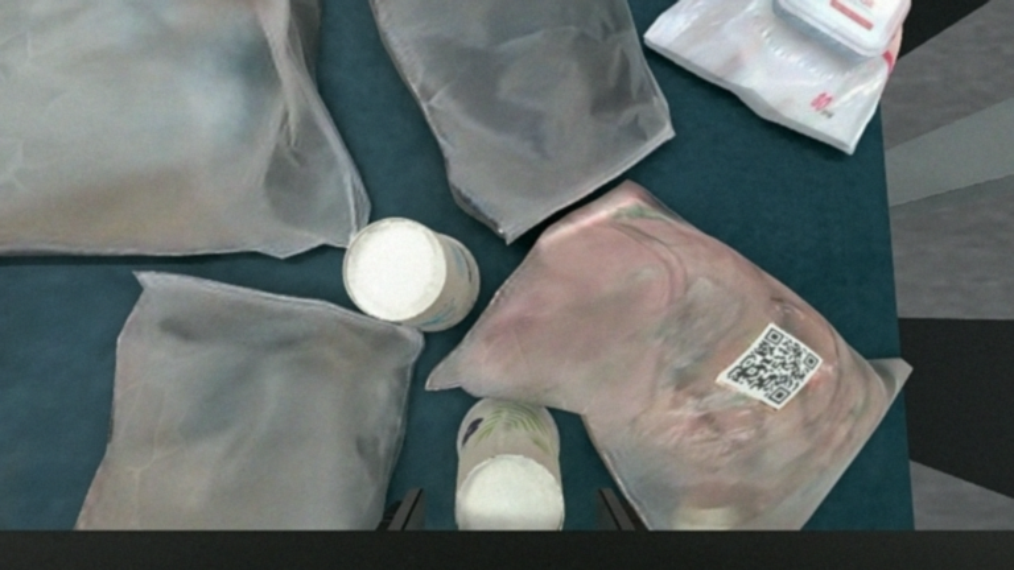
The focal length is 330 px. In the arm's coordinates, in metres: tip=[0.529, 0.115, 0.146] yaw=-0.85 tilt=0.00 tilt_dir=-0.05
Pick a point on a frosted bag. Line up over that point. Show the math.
Frosted bag: at (610, 338)
Spot straight below the gripper: (509, 441)
Error right in the picture ≈ 0.062 m
Error up in the picture ≈ 0.078 m
Picture right, in the arm's axes = (cos(yaw), sin(yaw)) = (cos(-0.85), sin(-0.85)) = (0.660, -0.751)
Picture up, in the arm's axes = (-sin(yaw), cos(yaw)) = (0.751, 0.660)
Move = error right × picture right + error up × picture up = 0.062 × (0.660, -0.751) + 0.078 × (0.751, 0.660) = (0.099, 0.005) m
Goal = tip + move = (0.529, 0.115) + (0.099, 0.005) = (0.628, 0.120) m
Distance to move = √(0.099² + 0.005²) = 0.099 m
Lined up before the move (within 0.02 m)? 0.099 ≥ 0.02, so no
